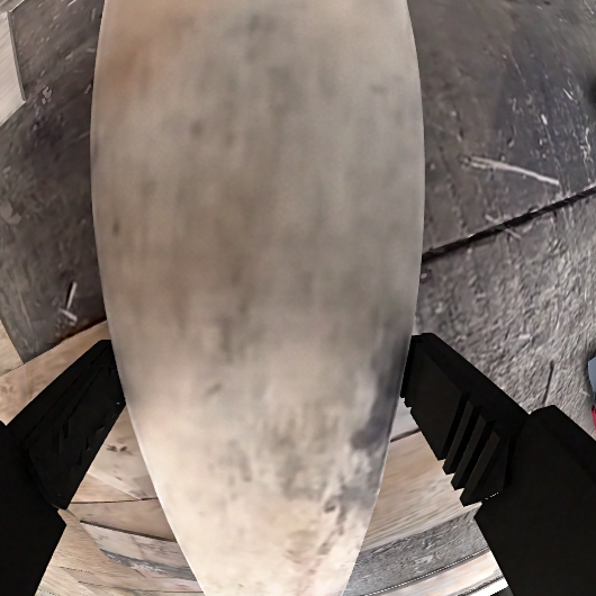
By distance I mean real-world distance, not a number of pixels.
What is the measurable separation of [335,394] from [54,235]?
114 millimetres

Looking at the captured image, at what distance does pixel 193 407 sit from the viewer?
0.215ft

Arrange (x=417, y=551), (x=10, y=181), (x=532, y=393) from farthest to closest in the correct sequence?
(x=417, y=551)
(x=532, y=393)
(x=10, y=181)

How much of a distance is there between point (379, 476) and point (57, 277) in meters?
0.132

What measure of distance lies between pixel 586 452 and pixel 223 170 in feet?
0.230

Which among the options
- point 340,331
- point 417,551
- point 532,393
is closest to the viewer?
point 340,331

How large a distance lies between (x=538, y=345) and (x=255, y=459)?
138 mm

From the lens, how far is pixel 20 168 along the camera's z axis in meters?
0.084

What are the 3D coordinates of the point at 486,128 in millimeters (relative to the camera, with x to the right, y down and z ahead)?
(73, -64, 94)

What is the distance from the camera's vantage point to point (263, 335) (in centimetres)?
6.2

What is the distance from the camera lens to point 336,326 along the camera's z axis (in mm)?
63

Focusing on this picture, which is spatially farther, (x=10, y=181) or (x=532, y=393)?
(x=532, y=393)

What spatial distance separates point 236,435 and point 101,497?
0.138 metres

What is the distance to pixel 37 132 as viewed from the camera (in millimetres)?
82

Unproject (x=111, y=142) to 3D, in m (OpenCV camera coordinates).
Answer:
(-0.035, -0.031, 0.048)

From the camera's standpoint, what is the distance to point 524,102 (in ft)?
0.299

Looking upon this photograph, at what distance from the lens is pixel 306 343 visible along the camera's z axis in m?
0.063

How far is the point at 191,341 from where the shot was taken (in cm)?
6.1

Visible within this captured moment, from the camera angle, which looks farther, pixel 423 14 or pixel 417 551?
pixel 417 551

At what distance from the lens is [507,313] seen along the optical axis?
0.115m

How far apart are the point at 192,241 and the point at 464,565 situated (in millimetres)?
315

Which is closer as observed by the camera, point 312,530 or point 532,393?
point 312,530

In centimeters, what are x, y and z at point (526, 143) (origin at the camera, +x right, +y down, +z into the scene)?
(9.5, -6.3, 9.6)
